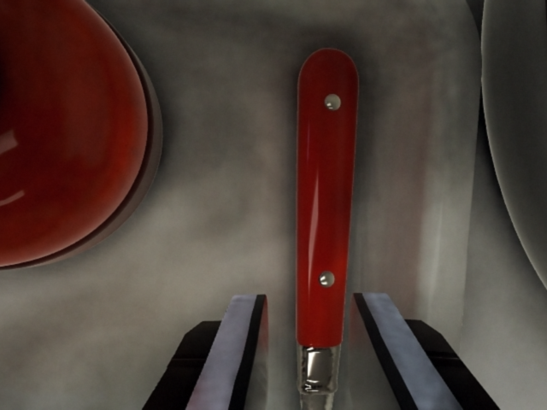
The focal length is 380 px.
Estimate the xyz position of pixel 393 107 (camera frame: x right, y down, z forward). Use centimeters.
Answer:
(3.7, -3.0, 11.6)

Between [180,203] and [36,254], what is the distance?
38mm

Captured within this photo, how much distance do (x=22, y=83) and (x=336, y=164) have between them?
74 mm

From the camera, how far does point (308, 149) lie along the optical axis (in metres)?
0.108

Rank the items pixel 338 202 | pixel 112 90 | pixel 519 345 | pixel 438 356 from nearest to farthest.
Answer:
pixel 438 356 < pixel 112 90 < pixel 338 202 < pixel 519 345

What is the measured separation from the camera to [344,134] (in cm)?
10.8

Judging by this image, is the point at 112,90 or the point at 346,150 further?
the point at 346,150

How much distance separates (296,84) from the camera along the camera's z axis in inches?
4.59

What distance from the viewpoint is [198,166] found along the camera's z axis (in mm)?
111

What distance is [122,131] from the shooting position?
8.0 cm

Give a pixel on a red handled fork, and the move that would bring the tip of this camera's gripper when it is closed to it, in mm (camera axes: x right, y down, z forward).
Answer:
(323,190), offset (7, -33, 31)

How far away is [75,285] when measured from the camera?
0.345ft

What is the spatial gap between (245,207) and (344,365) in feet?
0.193

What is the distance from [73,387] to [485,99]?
0.148 metres

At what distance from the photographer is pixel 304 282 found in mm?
108

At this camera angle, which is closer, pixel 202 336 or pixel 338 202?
pixel 202 336

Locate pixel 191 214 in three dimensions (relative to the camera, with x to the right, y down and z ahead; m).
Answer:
(-0.023, 0.003, 0.111)

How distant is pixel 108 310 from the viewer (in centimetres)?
10.7
